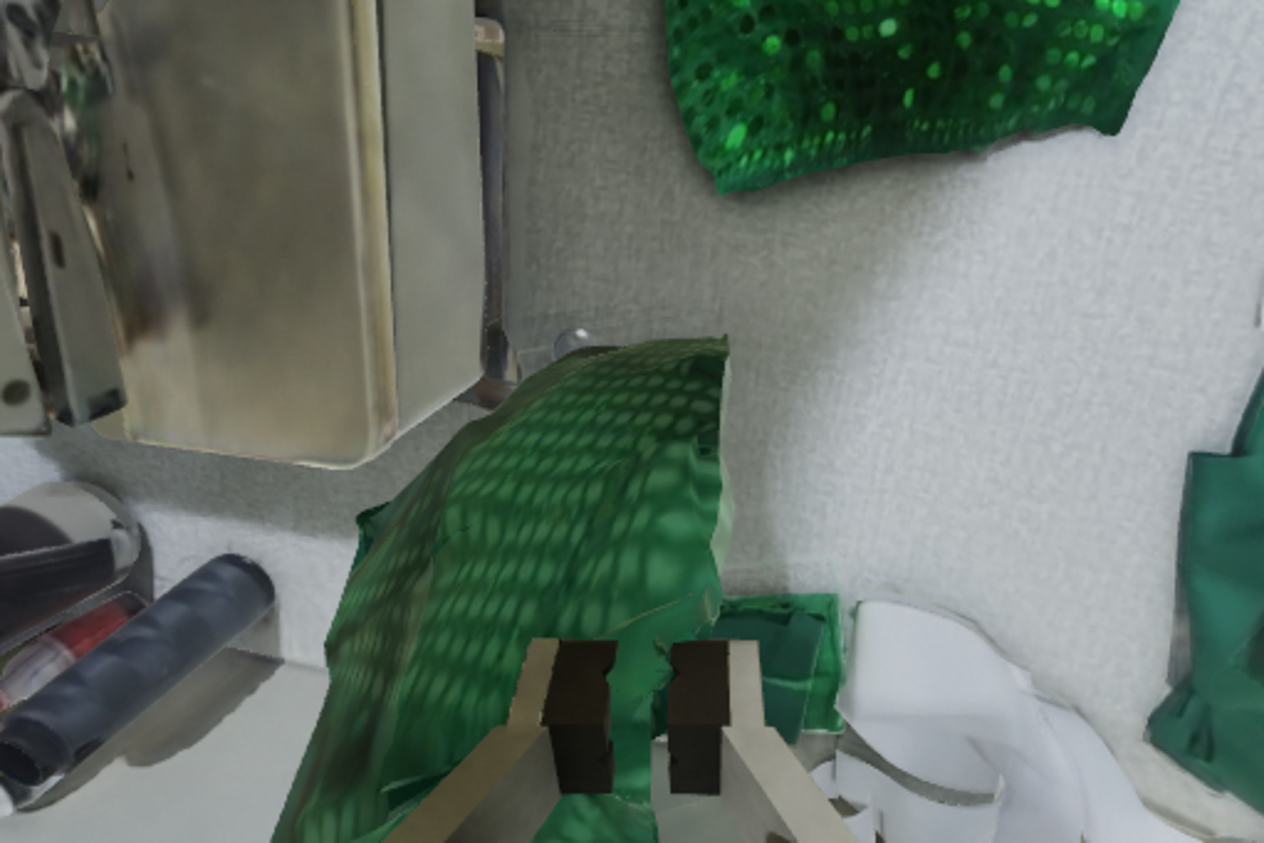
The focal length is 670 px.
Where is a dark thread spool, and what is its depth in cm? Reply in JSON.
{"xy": [137, 668], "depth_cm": 34.3}
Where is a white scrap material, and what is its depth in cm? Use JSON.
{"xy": [1035, 752], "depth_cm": 34.4}
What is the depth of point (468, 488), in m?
0.189
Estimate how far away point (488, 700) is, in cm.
13.7
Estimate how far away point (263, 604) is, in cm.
41.3
